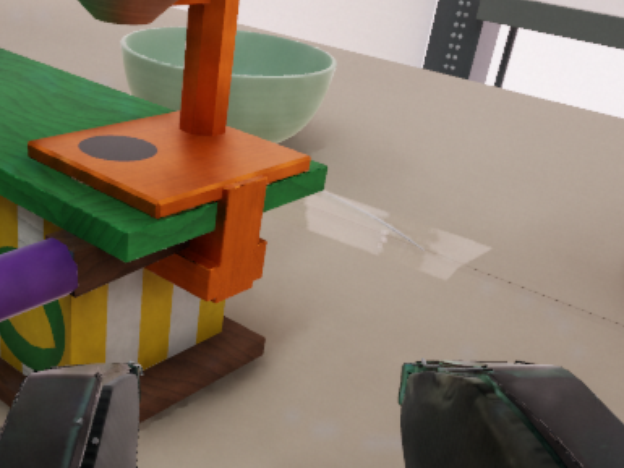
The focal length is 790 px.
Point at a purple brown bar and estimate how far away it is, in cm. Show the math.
Location: (55, 271)
Opposite edges: (50, 233), (73, 296)
Apparent size = √((73 − 50)² + (296 − 233)²) = 67 px
Physical size ≈ 1.7 cm
Distance from the camera = focal length × physical size / apparent size = 790 × 1.7 / 67 = 20.0 cm
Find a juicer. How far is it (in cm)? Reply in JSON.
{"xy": [214, 269], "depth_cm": 21.2}
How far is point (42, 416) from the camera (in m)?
0.068
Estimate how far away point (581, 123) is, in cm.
62.8
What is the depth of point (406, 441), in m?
0.099
